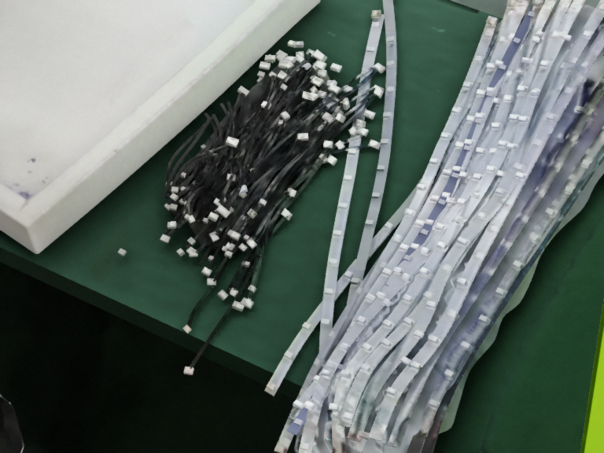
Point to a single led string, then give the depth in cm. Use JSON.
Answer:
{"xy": [290, 356], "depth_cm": 111.0}

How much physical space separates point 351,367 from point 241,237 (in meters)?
0.165

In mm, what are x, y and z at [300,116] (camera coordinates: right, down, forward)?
(-2, -92, 1233)

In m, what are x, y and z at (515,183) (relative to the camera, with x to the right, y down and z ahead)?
(0.168, -0.034, 1.156)

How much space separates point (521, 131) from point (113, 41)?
14.37 inches

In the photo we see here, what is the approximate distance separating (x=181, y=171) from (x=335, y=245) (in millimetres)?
141

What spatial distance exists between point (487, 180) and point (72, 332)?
966mm

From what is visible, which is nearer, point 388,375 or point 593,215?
point 388,375

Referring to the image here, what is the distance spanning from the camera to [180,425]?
1902mm

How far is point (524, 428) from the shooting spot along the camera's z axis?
3.505 feet

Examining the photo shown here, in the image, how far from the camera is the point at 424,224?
1.155 m

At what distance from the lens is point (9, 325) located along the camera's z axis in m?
2.006

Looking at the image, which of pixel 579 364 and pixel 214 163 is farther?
pixel 214 163

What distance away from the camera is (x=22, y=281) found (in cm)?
204.4

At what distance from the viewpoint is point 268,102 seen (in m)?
1.223

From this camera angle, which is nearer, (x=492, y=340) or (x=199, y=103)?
(x=492, y=340)

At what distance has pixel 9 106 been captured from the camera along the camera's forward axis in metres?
1.247

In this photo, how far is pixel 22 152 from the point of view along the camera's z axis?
1.219 meters
